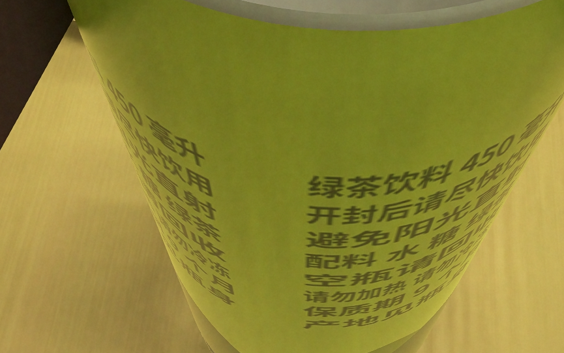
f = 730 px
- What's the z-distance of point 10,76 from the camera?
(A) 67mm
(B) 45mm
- A
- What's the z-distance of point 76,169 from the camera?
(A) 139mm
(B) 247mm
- B
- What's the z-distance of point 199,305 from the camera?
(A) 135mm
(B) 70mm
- A
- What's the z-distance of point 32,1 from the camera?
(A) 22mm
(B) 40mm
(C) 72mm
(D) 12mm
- C
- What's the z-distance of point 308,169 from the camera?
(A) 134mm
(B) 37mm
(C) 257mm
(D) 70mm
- D
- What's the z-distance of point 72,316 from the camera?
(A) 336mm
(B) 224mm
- B
